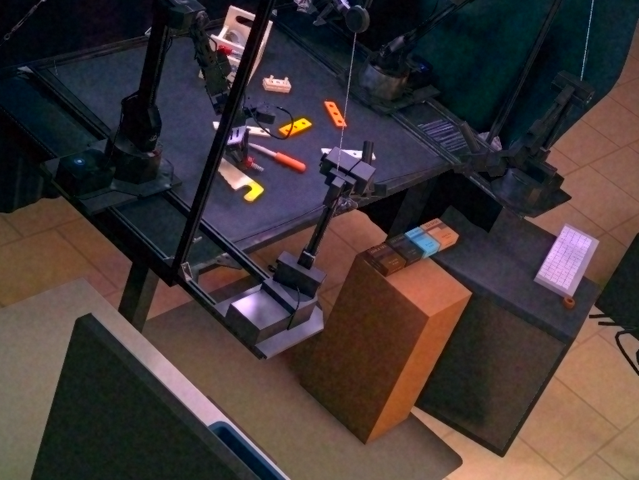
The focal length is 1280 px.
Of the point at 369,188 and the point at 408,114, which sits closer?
the point at 369,188

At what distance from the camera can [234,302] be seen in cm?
260.7

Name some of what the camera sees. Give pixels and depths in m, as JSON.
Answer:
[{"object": "light blue packet", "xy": [433, 247], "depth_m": 3.515}, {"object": "brown packet", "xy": [381, 252], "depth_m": 3.416}, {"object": "carton", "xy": [354, 348], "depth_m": 3.526}, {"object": "keyboard", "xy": [572, 242], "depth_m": 3.778}, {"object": "toy saw", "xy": [231, 178], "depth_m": 3.048}]

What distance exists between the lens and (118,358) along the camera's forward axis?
1.711m

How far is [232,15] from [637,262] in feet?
5.681

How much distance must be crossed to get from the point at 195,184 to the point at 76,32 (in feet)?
1.787

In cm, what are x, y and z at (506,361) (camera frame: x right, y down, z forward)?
(52.4, 33.9, 358.6)

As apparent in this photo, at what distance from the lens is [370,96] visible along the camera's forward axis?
3.525 m

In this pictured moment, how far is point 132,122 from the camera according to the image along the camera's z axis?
9.334 feet

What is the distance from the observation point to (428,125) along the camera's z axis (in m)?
3.562

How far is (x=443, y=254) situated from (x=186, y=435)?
6.496 feet

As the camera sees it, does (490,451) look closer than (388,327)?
No

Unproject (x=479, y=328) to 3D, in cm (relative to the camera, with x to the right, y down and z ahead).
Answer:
(44.8, 24.8, 357.5)

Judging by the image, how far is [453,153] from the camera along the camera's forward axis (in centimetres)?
348.7

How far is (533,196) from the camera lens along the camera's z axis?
3.314 metres

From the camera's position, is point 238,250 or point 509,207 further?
point 509,207

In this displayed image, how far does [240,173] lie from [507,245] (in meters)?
0.976

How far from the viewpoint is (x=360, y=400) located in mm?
3569
